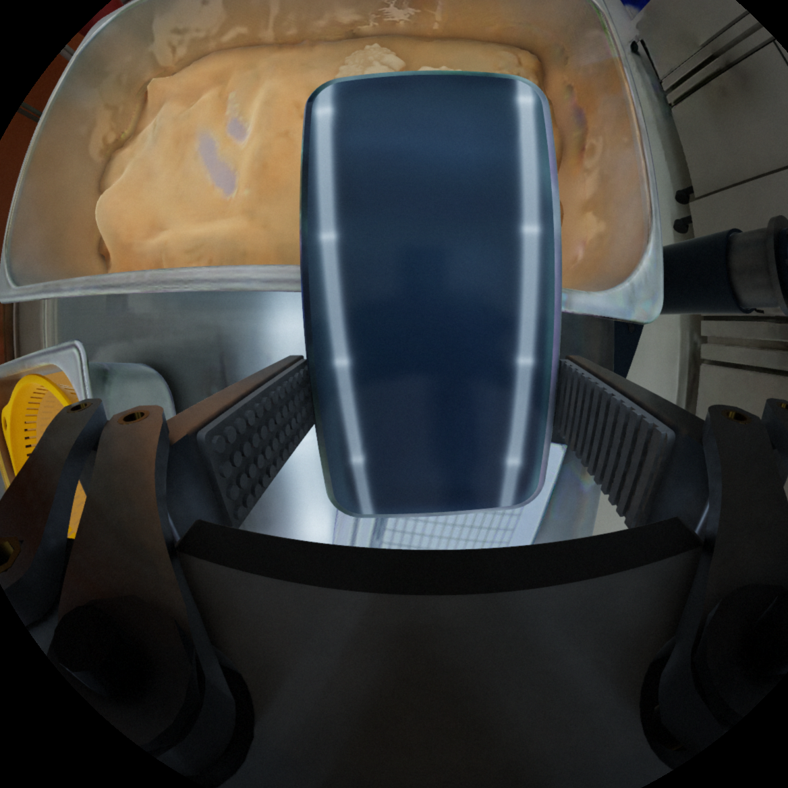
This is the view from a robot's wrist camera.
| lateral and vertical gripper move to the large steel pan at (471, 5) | Right: 38 mm and up: 316 mm. |
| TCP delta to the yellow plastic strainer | Left: 291 mm, down: 23 mm and forward: 24 mm. |
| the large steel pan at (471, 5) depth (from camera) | 175 mm. |
